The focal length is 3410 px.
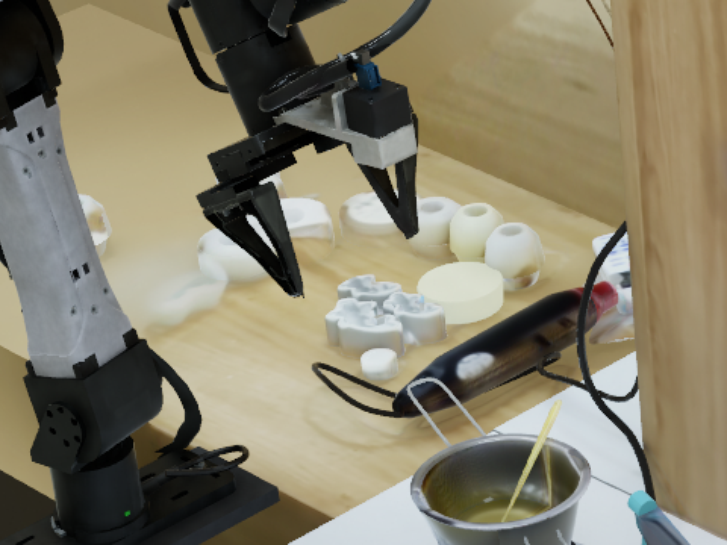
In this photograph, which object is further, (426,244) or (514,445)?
(426,244)

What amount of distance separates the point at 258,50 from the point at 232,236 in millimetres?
119

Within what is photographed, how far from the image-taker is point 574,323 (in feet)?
8.648

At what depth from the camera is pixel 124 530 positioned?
2434 mm

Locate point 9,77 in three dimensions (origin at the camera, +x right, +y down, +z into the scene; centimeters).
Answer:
(-23.8, -13.1, 229.8)

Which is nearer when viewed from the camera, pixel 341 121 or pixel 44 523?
pixel 341 121

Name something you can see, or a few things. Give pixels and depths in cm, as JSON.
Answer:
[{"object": "round mold", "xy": [514, 252], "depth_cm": 274.2}, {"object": "white mold", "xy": [418, 324], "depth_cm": 269.1}, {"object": "cream round disc", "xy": [468, 282], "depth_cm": 273.9}]

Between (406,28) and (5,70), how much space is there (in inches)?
13.68

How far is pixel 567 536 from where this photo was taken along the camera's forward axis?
2.259 meters

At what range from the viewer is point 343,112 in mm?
2067

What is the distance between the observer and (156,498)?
2.478 meters

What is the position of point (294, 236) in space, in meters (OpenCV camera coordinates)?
(-0.057, -0.030, 2.829)

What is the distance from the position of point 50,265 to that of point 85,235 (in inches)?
1.41

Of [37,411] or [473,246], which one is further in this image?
[473,246]

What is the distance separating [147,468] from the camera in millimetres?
2518

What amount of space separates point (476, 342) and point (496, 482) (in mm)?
289

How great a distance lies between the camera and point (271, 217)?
82.53 inches

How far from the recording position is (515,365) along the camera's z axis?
8.542 ft
